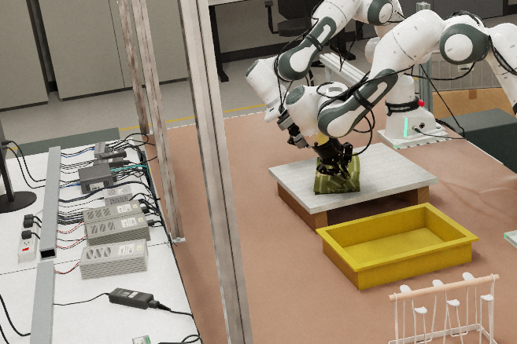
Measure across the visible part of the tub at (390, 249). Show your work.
Actual size ≈ 38.3 cm
Opposite edges: (331, 261), (465, 228)
Apparent size = √((465 - 331)² + (261 - 228)²) = 138 px
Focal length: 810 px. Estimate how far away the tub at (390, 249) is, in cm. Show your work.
Distance from the camera = focal length × actual size / apparent size = 810 × 38.3 / 138 = 224.8 cm
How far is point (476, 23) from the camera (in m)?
2.060
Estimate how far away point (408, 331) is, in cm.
196.0
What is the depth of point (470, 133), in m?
4.054
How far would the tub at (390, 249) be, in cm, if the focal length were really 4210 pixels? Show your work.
Distance from the camera = focal length × actual size / apparent size = 4210 × 38.3 / 138 = 1168.4 cm
